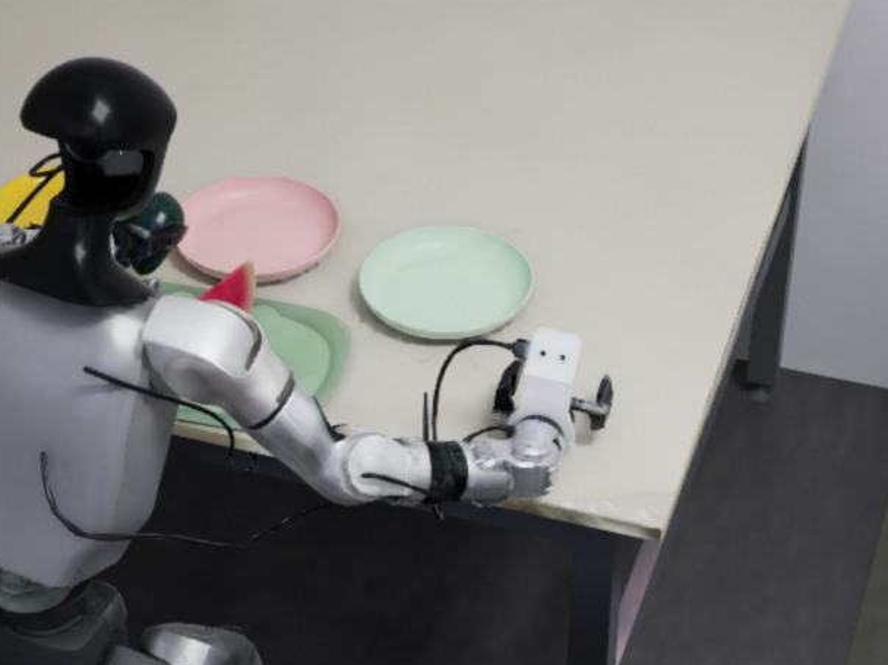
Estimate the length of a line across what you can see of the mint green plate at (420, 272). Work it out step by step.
Real size: about 19.2 cm
Edge pixels: (358, 282), (532, 282)
Size in pixels = 532 - 358 = 174 px
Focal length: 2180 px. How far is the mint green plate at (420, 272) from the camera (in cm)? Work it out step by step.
Distance from the camera = focal length * real size / size in pixels = 2180 * 19.2 / 174 = 240.6 cm
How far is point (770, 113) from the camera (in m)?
2.690
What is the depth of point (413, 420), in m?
2.264
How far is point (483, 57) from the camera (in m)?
2.799
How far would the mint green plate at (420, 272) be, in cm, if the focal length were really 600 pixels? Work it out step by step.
Distance from the camera = focal length * real size / size in pixels = 600 * 19.2 / 174 = 66.2 cm
